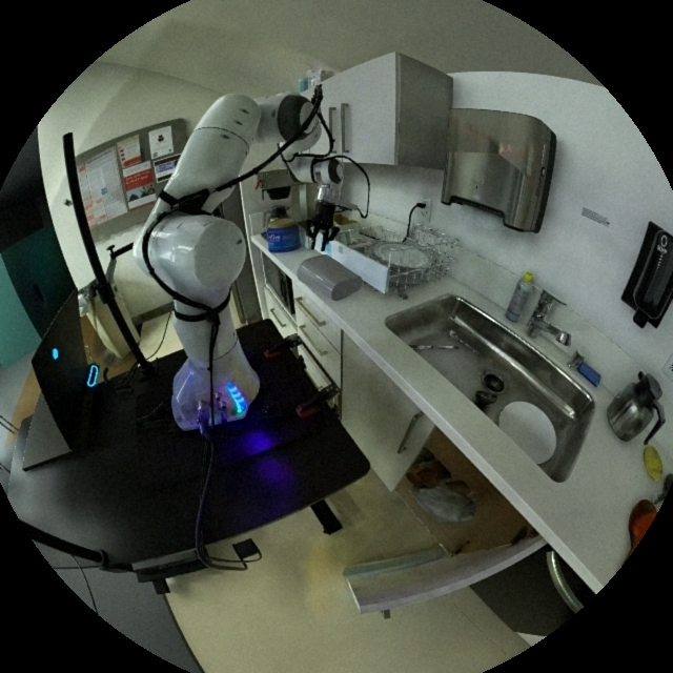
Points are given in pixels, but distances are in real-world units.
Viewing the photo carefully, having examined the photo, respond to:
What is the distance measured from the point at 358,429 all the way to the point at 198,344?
90.3 centimetres

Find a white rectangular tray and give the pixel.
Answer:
(350, 258)

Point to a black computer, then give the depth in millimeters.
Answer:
(63, 354), 396 millimeters

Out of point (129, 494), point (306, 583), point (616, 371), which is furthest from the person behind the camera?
point (306, 583)

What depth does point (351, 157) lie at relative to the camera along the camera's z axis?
2.902 feet

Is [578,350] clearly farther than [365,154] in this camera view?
No

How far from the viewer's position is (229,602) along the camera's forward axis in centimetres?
61.5

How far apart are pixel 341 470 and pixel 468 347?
0.72 meters

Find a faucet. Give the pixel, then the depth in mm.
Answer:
(538, 317), 681 mm

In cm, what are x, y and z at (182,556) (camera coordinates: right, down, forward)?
(-64.3, 91.9, 62.3)

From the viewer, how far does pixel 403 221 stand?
1215mm

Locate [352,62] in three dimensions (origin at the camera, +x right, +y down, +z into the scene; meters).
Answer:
(0.082, -1.370, 0.722)

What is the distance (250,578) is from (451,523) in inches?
38.23

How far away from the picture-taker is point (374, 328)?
771 mm

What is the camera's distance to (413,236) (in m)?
1.18

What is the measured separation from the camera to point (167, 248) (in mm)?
263

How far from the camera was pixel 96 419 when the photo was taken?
18.86 inches

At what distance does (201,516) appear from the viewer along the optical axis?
0.33 m

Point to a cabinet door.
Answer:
[378,117]

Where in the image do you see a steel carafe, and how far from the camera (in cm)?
(612, 410), 41.0 cm

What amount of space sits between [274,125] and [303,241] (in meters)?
0.99

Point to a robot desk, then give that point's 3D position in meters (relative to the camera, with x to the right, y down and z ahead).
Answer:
(142, 475), at (-0.433, 0.311, 0.385)

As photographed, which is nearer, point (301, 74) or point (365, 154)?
point (365, 154)
